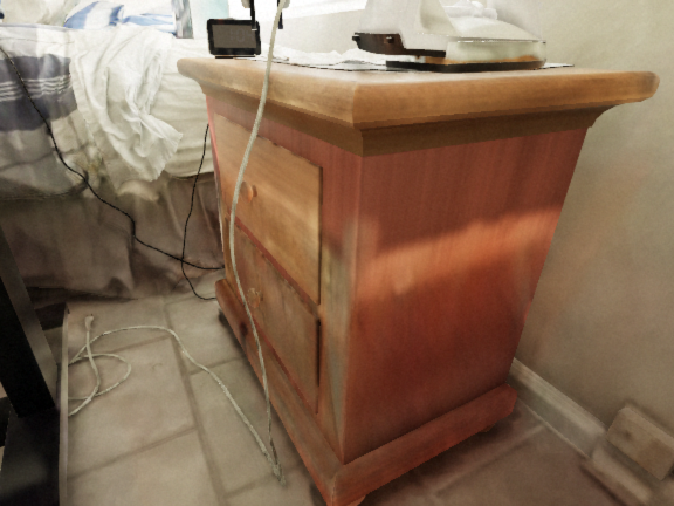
the white bed sheet at column 108, row 96 camera depth - 85.2 cm
depth of the white iron power cord at column 256, row 125 - 42.0 cm
depth of the wooden furniture at column 281, row 315 - 64.8 cm
the spot at pixel column 348, row 485 depth from viewpoint - 56.2 cm
the spot at pixel column 500, row 257 depth value - 54.4 cm
range to the spot at pixel column 335, row 87 - 31.0 cm
